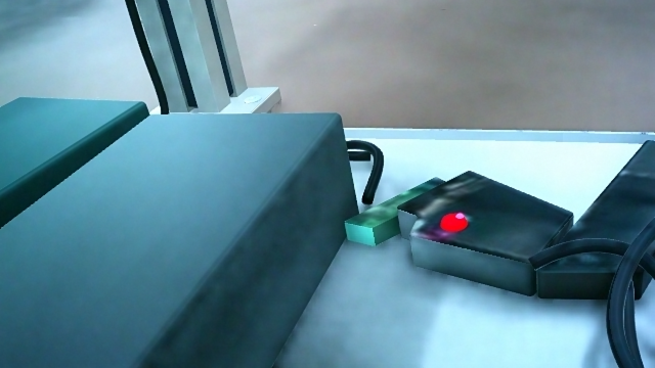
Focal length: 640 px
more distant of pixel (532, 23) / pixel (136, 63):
pixel (136, 63)
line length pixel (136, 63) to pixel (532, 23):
13.6 inches
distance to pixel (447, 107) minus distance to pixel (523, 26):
-4.0 inches
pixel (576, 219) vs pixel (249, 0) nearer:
pixel (576, 219)
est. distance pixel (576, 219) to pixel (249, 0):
21.4 inches
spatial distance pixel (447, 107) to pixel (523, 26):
5.8 inches
